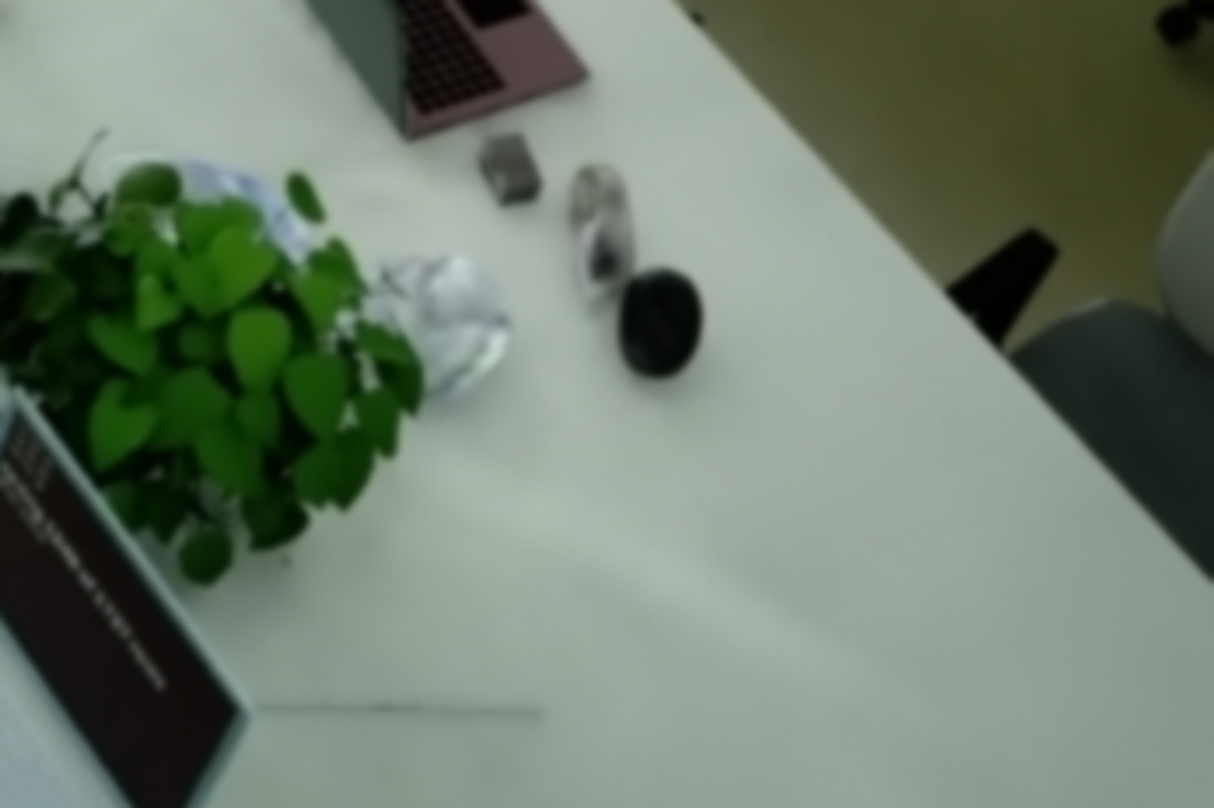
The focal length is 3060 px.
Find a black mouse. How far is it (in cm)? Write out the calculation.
Pixel: (655, 341)
Edge pixels: (659, 265), (659, 381)
Size in the image = 381 − 265 = 116 px
Physical size ≈ 11.7 cm
Distance from the camera = focal length × physical size / size in the image = 3060 × 11.7 / 116 = 308.6 cm
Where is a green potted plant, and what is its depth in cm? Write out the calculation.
Pixel: (236, 351)
Edge pixels: (56, 183), (346, 514)
Size in the image = √((346 − 56)² + (514 − 183)²) = 440 px
Physical size ≈ 41.2 cm
Distance from the camera = focal length × physical size / size in the image = 3060 × 41.2 / 440 = 286.5 cm
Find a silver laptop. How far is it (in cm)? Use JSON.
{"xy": [82, 715], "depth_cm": 268.9}
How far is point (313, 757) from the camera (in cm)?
277.5
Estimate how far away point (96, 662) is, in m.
2.648
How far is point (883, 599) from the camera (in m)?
2.995
